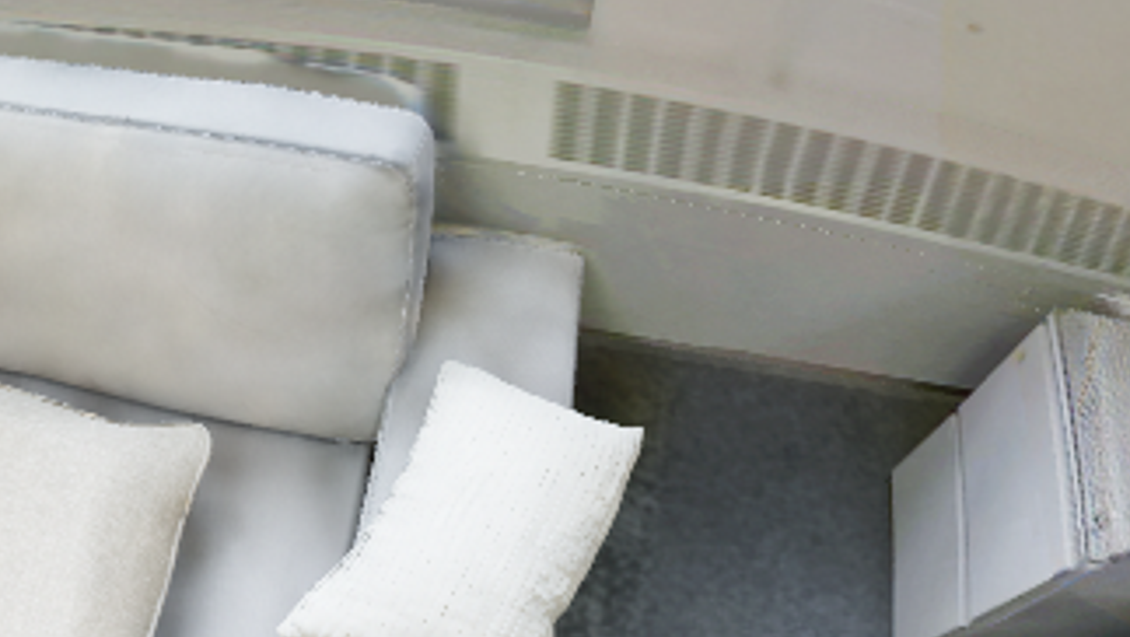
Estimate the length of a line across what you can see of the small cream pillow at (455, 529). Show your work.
True size ≈ 24.2 cm
Edges: (388, 496), (576, 590)
Size in pixels = √((576 - 388)² + (590 - 496)²) = 210 px
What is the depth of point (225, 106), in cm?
106.5
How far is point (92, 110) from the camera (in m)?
1.046
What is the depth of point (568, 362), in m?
1.300
